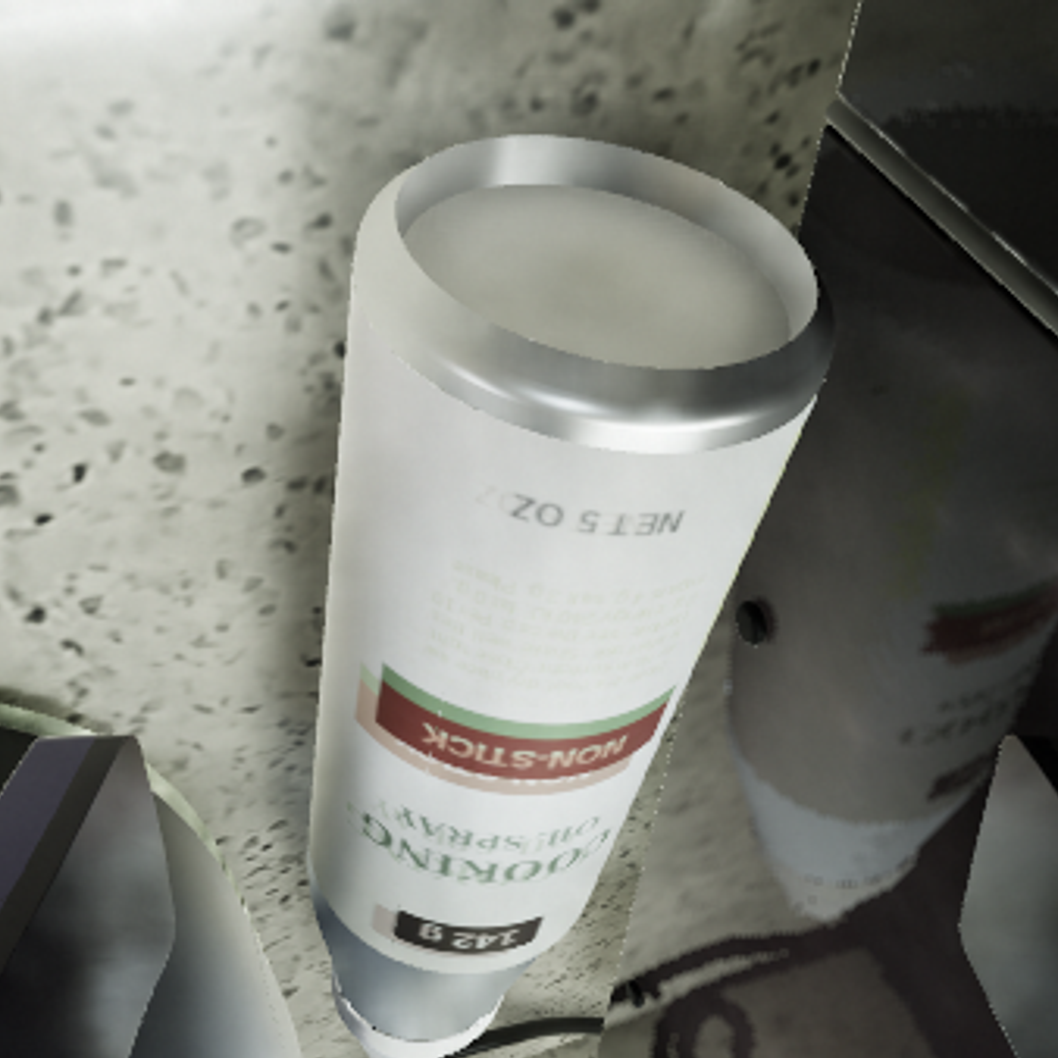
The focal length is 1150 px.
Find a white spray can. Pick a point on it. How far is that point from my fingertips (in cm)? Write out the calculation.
Where the fingertips would meet: pixel (562, 788), depth: about 10.1 cm
White spray can: pixel (483, 439), depth: about 11.2 cm
Forward = object depth - fingertip depth = 11.2 - 10.1 = 1.1 cm
Right of the fingertips: about -0.7 cm
Down from the fingertips: about -3.3 cm
Straight-line distance = sqrt(forward^2 + right^2 + down^2) = sqrt(1.1^2 + (-0.7)^2 + (-3.3)^2) = 3.5 cm
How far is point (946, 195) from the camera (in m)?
0.11
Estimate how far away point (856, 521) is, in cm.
13.7
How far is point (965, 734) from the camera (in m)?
0.13
